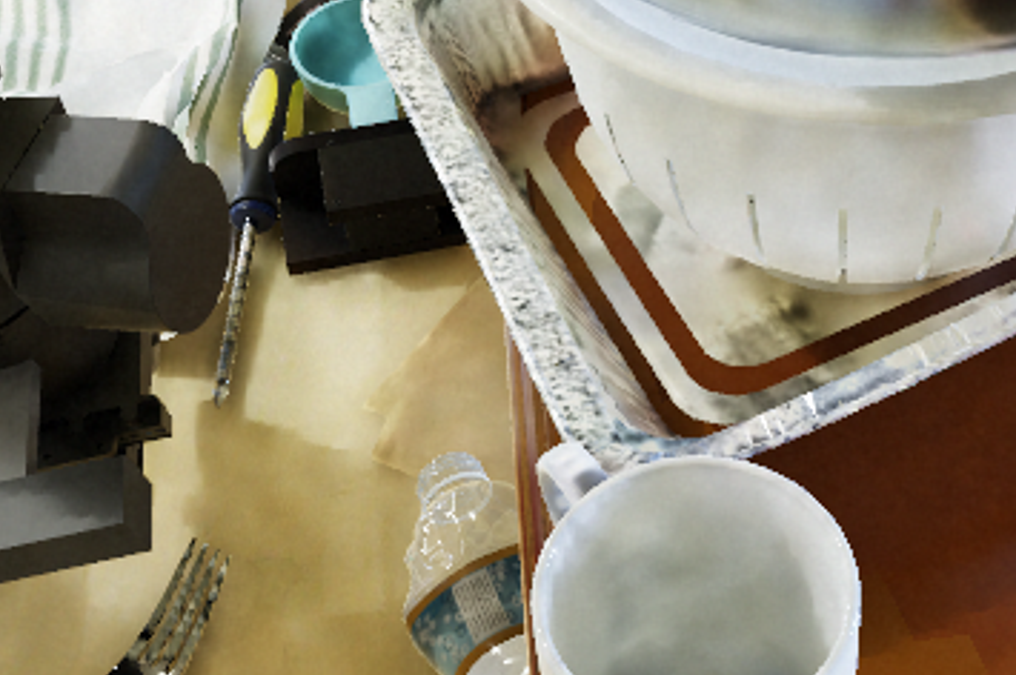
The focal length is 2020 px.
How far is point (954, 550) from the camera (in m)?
0.631
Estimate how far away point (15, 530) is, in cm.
67.2
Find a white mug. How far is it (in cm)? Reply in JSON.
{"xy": [648, 579], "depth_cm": 56.6}
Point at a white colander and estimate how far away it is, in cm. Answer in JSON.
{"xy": [662, 110], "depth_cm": 60.8}
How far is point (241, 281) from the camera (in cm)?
90.8
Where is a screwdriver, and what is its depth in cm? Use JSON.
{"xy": [264, 112], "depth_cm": 96.3}
